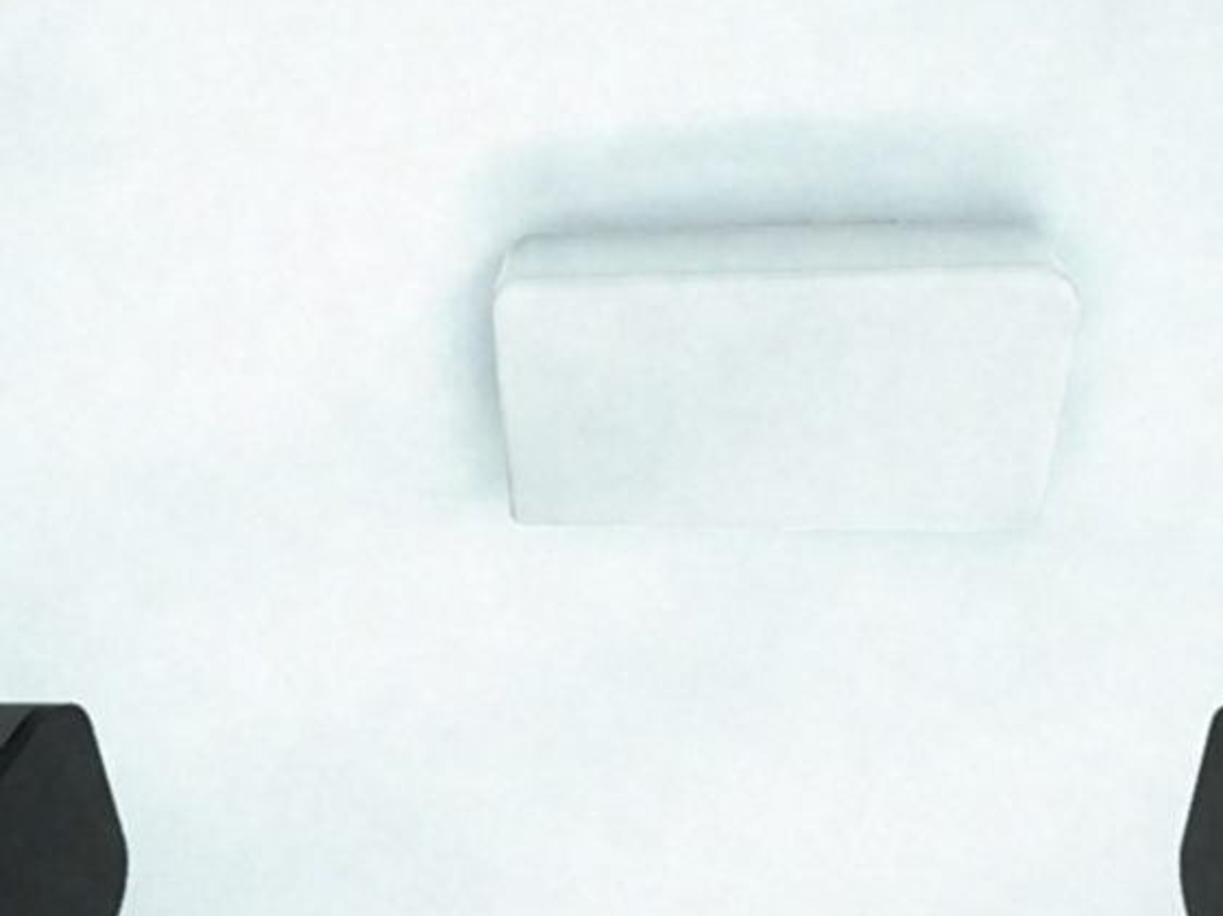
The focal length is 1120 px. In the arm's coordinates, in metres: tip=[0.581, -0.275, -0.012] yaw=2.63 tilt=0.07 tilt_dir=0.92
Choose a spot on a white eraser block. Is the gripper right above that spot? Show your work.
White eraser block: at (825, 398)
Going straight down, the gripper lands at: (666, 517)
Offset right in the image ≈ 0.016 m
Offset up in the image ≈ 0.015 m
Image right, in the arm's axes = (cos(yaw), sin(yaw)) = (cos(2.63), sin(2.63)) = (-0.872, 0.490)
Image up, in the arm's axes = (-sin(yaw), cos(yaw)) = (-0.490, -0.872)
Move = offset right × image right + offset up × image up = 0.016 × (-0.872, 0.490) + 0.015 × (-0.490, -0.872) = (-0.021, -0.005) m
New position = tip + move = (0.581, -0.275) + (-0.021, -0.005) = (0.560, -0.280) m
Distance to move = √((-0.021)² + (-0.005)²) = 0.022 m
Lined up (within 0.02 m)? 0.022 ≥ 0.02, so no
